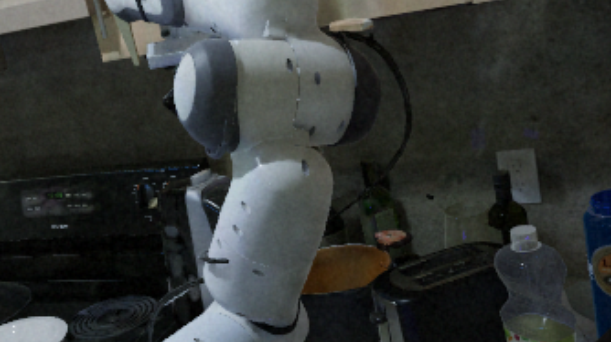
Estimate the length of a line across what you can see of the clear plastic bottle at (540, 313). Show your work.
Physical size ≈ 9.8 cm
Edges: (503, 320), (566, 309)
Size in pixels = √((566 − 503)² + (320 − 309)²) = 64 px
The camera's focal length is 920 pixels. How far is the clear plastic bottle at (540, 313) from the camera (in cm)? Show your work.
Depth = focal length × physical size / size in pixels = 920 × 9.8 / 64 = 140.9 cm
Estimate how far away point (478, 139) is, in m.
1.79
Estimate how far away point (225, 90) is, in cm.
89.9
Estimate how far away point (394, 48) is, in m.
1.80
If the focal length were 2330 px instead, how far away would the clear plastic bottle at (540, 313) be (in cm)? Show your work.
Depth = focal length × physical size / size in pixels = 2330 × 9.8 / 64 = 356.8 cm
